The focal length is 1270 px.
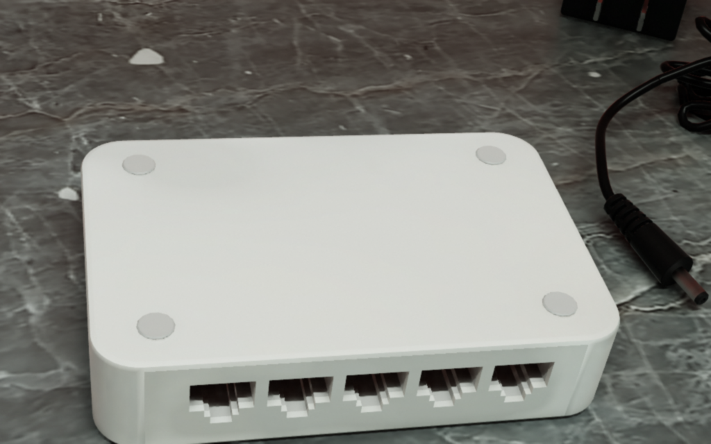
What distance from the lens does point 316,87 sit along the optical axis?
0.341 metres

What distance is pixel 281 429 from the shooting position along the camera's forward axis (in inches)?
9.42

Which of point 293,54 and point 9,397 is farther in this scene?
point 293,54

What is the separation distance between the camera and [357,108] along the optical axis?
1.098ft

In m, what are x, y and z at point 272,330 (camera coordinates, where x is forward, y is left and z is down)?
(0.233, 0.015, 0.020)

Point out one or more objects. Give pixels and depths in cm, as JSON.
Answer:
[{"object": "network switch", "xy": [191, 257], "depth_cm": 24.6}]

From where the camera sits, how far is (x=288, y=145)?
0.279 meters

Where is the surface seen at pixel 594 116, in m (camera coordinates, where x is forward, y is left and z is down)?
(0.344, -0.065, -0.029)

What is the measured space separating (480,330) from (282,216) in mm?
49

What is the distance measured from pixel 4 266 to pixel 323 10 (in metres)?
0.142

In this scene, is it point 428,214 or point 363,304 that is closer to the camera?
point 363,304

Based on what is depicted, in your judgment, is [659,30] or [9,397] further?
[659,30]

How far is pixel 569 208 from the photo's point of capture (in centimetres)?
31.0

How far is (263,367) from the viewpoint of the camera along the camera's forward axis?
22.8 cm

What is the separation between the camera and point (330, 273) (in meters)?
0.247

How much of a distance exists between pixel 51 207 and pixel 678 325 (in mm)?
144

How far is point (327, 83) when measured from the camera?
0.343 m

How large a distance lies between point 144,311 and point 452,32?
17.1cm
